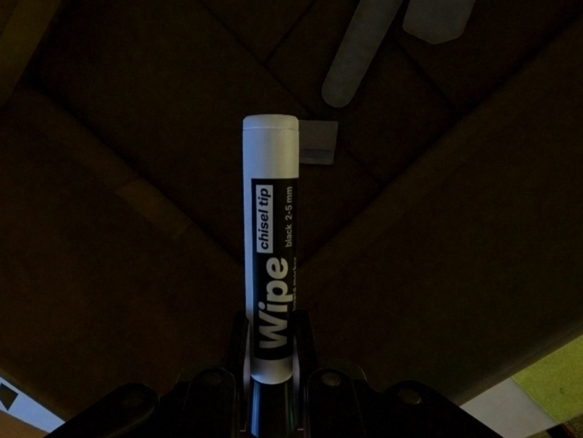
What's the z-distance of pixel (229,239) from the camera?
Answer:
39.6 centimeters
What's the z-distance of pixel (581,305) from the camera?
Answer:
12.6 centimeters
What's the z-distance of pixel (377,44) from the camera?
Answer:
31.0 centimeters
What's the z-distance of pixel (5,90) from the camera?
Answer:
26.7 centimeters
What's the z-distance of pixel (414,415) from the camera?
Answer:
7.6 centimeters
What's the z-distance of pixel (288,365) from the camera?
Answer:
12.1 centimeters
